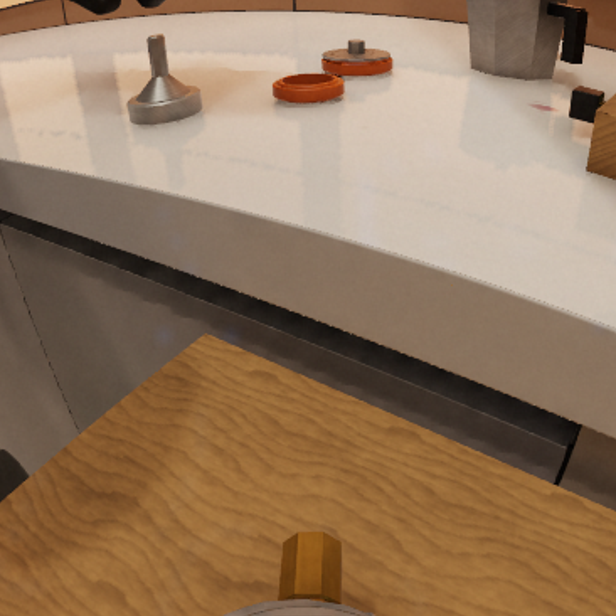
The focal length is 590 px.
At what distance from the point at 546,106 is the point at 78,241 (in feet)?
1.003

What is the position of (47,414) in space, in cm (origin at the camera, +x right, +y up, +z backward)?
(-26.7, -10.3, -56.0)

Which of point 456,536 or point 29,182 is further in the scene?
point 29,182

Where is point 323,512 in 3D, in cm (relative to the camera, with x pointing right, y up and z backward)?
(0.5, -6.6, -18.3)

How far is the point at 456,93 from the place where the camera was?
36.4 cm

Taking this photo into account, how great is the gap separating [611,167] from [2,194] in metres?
0.347

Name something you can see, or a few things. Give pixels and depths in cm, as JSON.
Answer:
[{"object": "ring", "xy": [318, 90], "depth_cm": 33.7}, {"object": "large jug", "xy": [499, 12], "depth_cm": 37.8}, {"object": "valve", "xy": [308, 579], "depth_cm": 11.9}]

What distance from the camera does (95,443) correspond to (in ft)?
0.699

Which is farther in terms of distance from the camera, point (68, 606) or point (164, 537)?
point (164, 537)

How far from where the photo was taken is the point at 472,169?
9.83 inches

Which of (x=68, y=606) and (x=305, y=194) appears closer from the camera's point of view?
(x=68, y=606)

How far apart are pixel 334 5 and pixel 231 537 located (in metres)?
0.783

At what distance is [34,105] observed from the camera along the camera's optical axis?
0.436 metres

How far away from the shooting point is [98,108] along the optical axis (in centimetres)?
38.8

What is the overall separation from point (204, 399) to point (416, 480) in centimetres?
9.0

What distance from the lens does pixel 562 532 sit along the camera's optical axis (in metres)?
0.168

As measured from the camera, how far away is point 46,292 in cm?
40.1

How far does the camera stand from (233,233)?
0.231 m
